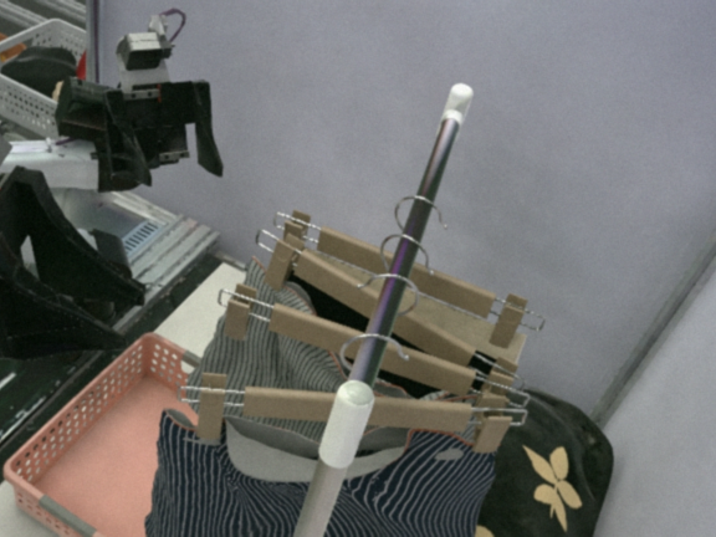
The distance between the lens and the clothes rack seen at column 335, row 466 is 55.2 cm.
The distance between the lens and the white basket seen at column 1, row 98 is 163.3 cm.
The distance between the lens and the point at column 311, row 64 is 121.1 cm.
The distance between the lens and the wooden hanger seen at column 382, row 410 is 65.5 cm.
